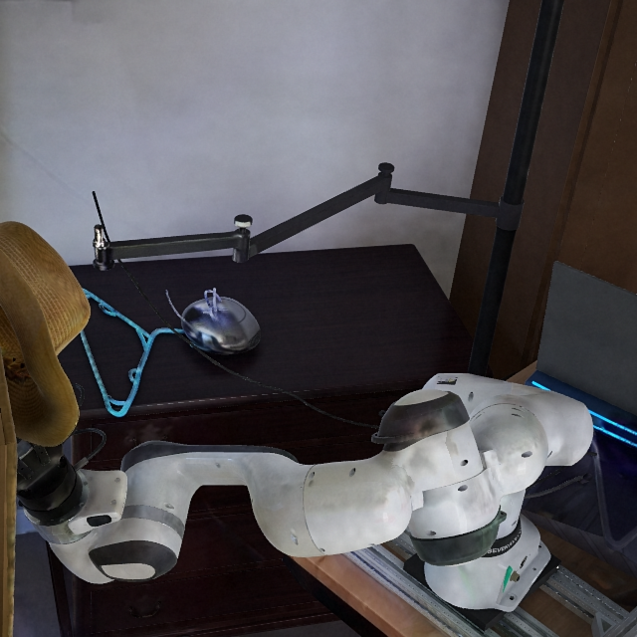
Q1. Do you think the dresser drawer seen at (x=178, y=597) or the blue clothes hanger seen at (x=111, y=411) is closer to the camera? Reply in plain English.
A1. Should be the blue clothes hanger.

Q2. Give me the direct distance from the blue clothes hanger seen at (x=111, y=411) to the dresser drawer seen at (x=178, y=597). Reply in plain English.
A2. 1.9 feet or so.

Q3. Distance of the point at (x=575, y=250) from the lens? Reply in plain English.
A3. The depth is 8.6 feet.

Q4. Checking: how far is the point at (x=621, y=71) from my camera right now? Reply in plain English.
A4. The depth is 7.8 feet.

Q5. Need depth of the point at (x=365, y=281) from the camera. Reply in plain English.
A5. About 9.4 feet.

